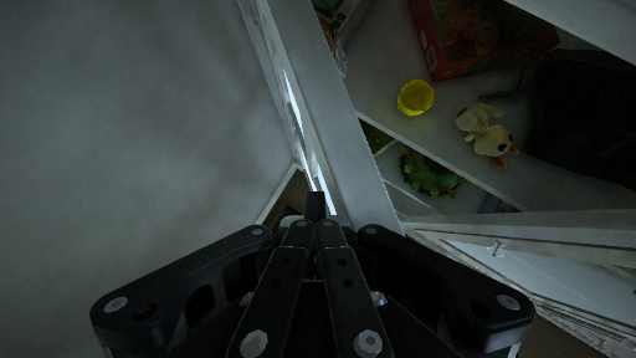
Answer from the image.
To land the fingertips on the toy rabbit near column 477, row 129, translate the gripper 0.26 m to the right, 0.01 m up and 0.25 m forward.
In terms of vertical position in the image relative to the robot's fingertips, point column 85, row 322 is further down.
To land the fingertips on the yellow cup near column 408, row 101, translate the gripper 0.16 m to the right, 0.05 m up and 0.32 m forward.
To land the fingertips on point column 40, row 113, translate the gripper 0.20 m to the left, 0.05 m up and 0.04 m forward.
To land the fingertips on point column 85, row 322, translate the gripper 0.34 m to the left, 0.25 m down and 0.12 m forward.
